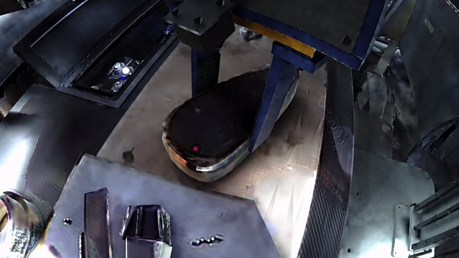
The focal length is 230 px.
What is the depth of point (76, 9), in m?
0.369
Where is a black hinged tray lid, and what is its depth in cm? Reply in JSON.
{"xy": [52, 43], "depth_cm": 33.4}
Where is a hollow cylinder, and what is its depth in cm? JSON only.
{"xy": [18, 217], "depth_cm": 16.3}
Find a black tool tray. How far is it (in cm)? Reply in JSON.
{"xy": [140, 39], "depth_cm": 47.6}
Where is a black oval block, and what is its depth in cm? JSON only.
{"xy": [209, 149], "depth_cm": 16.3}
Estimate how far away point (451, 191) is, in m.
0.327
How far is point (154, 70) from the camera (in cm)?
31.6
